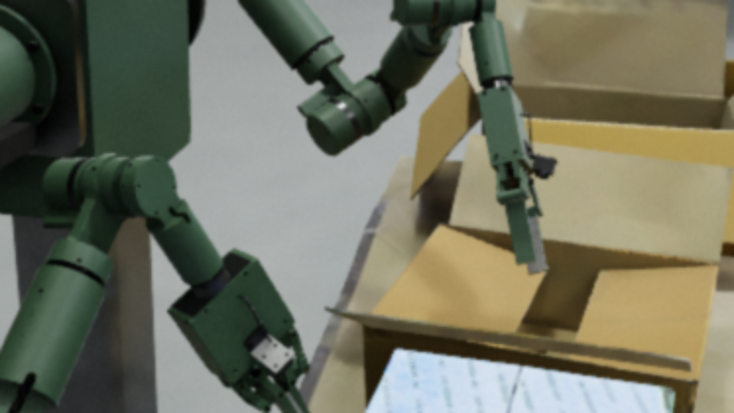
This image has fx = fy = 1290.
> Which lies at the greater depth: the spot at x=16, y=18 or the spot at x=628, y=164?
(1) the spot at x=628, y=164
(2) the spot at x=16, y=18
1
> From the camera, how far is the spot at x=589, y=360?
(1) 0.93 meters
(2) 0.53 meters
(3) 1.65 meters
3
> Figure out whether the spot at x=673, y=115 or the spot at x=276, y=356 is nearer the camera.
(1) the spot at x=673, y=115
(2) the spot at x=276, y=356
2
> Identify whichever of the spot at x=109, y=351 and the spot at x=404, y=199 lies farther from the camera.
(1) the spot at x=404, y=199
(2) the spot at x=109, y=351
1
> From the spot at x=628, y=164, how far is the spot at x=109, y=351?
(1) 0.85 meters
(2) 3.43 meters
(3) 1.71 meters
1
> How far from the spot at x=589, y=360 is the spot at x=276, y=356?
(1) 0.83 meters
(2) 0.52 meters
2
